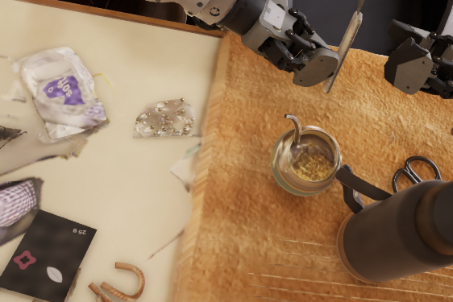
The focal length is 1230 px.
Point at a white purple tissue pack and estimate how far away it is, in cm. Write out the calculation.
Location: (69, 79)
Edges: (43, 50), (82, 132)
Size in pixels = √((82 − 43)² + (132 − 50)²) = 91 px
Real size ≈ 11.0 cm
Distance = focal length × real size / size in pixels = 1230 × 11.0 / 91 = 148.7 cm
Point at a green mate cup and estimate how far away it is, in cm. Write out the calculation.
Location: (321, 155)
Edges: (288, 191), (319, 127)
Size in pixels = √((319 − 288)² + (191 − 127)²) = 71 px
Real size ≈ 8.5 cm
Distance = focal length × real size / size in pixels = 1230 × 8.5 / 71 = 147.3 cm
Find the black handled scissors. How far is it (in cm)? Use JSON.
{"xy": [413, 179], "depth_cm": 156.8}
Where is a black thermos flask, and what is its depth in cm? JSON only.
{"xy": [367, 246], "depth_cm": 141.1}
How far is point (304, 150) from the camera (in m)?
1.470
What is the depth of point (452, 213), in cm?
125.9
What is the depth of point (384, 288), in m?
1.527
